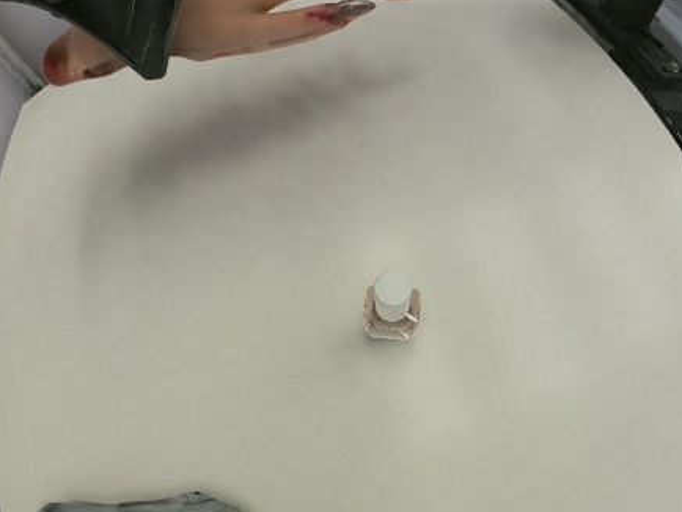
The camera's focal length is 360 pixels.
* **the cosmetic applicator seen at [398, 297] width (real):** 14mm
